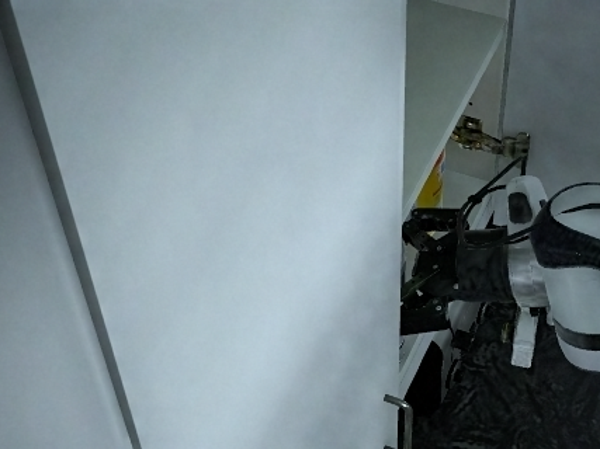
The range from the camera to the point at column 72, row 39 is 19 inches.
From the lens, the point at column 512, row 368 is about 79 inches away.
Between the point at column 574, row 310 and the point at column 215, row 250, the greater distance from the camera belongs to the point at column 574, row 310.
